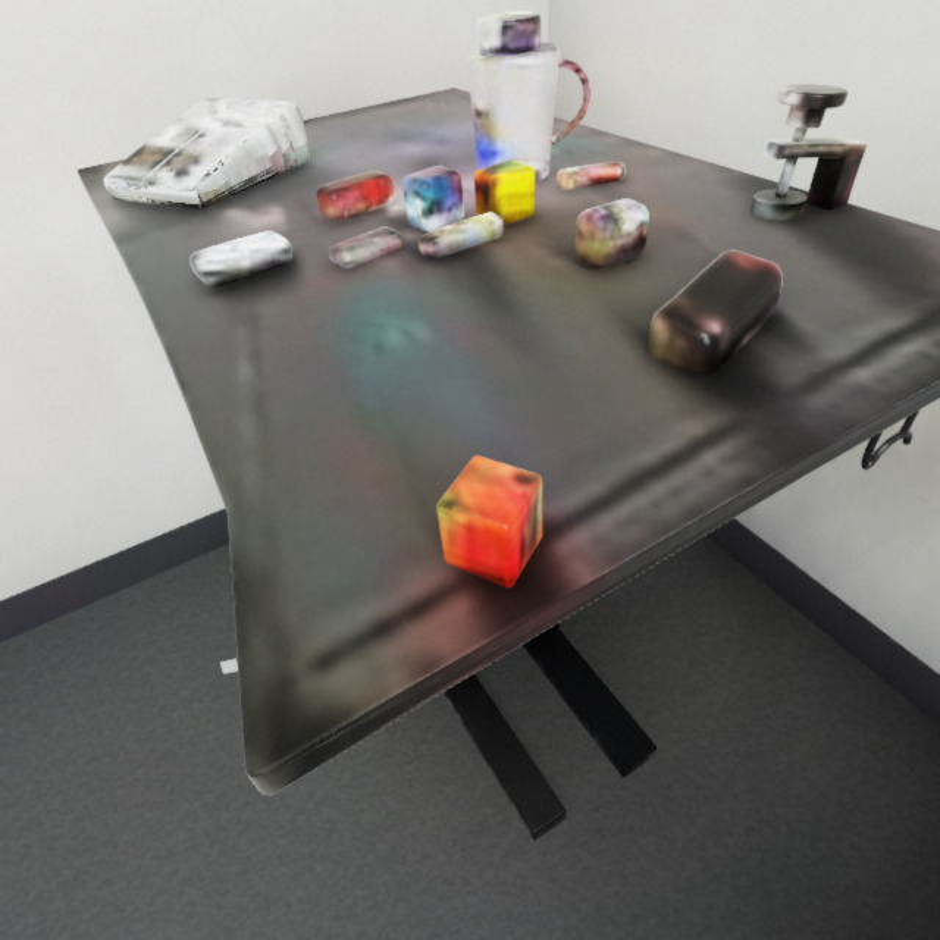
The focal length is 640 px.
Camera-wise, the white rounded block at [254, 247] or the red rounded block at [375, 188], which is closer?

Should be the white rounded block.

Measure the width of the dark rounded block at [718, 316] from the image. Answer in centimetres.

It measures about 5.8 cm.

How broad is the white rounded block at [254, 247] in centimetres?

I'd put it at 3.9 cm.

